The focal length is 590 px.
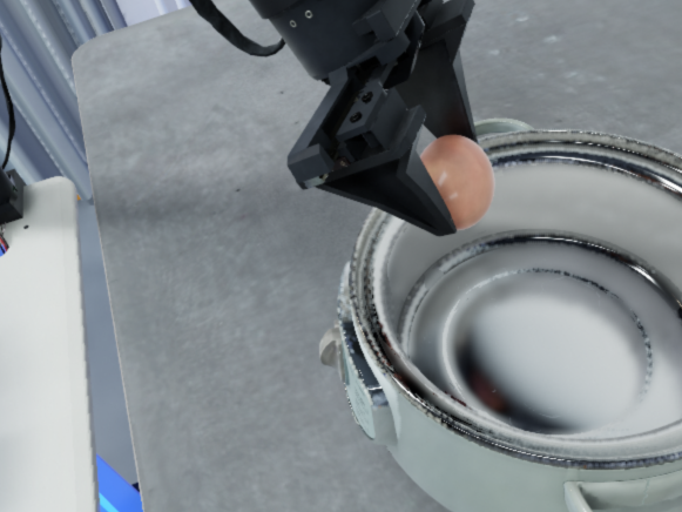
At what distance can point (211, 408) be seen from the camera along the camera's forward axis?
0.461 metres

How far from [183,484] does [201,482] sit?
13 millimetres

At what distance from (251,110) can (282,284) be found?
0.288 metres

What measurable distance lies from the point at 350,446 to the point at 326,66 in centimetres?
27.5

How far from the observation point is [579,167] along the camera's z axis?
0.400 metres

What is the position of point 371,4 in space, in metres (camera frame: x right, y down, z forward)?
(0.012, -0.101, 0.238)

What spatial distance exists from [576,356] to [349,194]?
8.18 inches

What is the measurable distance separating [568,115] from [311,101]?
0.967ft

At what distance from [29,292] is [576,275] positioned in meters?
0.496

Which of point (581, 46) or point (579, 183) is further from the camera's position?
point (581, 46)

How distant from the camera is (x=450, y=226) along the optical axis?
291 millimetres

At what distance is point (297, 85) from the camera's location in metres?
0.750

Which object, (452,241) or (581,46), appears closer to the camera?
(452,241)

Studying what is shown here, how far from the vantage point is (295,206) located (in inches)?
23.63

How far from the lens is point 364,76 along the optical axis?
0.264 m

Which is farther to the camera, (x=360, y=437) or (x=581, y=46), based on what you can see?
(x=581, y=46)

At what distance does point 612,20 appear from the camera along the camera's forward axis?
0.728 metres

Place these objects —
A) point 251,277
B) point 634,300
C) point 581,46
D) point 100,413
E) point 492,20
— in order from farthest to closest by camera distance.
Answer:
point 100,413, point 492,20, point 581,46, point 251,277, point 634,300

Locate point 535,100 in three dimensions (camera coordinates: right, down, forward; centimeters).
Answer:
(21.4, -17.0, 64.8)

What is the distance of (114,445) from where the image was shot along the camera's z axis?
1.310 metres

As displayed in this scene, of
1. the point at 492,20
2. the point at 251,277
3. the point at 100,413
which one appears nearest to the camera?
the point at 251,277

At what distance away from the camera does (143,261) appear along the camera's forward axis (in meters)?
0.584

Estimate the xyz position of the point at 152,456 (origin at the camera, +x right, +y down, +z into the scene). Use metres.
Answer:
(-0.141, 0.150, 0.443)
